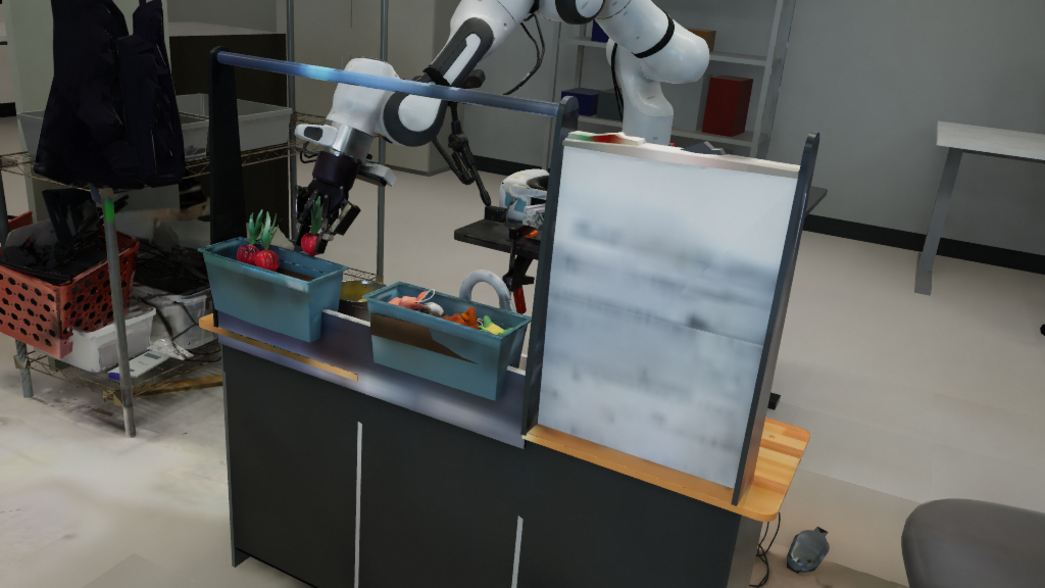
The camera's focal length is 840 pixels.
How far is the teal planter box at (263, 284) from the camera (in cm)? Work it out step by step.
Actual span ≈ 25.7 cm
Edge pixels: (206, 267), (338, 307)
Span in pixels = √((338 − 206)² + (307 − 267)²) = 138 px
Depth = focal length × actual span / span in pixels = 840 × 25.7 / 138 = 156.4 cm
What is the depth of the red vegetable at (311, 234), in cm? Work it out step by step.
Actual span ≈ 10.1 cm
Edge pixels: (310, 256), (313, 200)
Span in pixels = √((313 − 310)² + (256 − 200)²) = 56 px
Depth = focal length × actual span / span in pixels = 840 × 10.1 / 56 = 151.5 cm
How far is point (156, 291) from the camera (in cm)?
243.0
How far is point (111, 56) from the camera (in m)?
1.900
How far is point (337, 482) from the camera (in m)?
1.583
